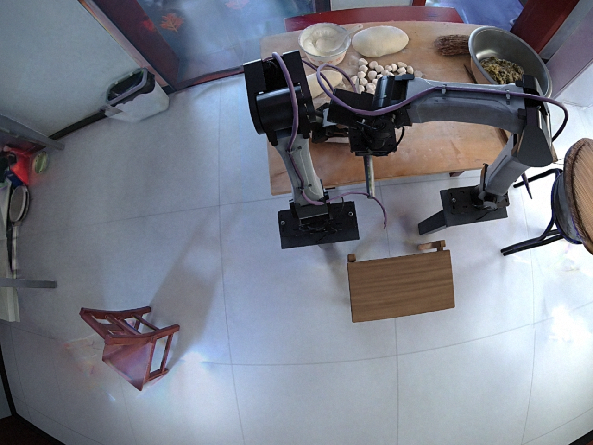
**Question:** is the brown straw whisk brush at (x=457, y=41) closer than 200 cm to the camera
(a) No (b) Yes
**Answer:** b

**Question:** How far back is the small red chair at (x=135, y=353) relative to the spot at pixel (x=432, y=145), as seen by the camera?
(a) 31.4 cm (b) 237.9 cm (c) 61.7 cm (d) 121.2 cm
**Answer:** a

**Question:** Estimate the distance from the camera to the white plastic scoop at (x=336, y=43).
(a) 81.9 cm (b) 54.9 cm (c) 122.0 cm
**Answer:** a

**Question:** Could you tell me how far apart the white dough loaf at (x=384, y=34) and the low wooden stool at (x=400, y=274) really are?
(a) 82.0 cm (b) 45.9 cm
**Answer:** a

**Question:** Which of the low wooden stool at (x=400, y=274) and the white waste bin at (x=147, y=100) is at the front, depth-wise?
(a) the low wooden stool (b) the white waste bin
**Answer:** a

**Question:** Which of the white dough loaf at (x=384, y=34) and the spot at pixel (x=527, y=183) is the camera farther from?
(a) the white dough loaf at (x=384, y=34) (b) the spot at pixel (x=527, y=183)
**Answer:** a

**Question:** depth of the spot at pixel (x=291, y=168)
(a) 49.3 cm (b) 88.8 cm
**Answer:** a

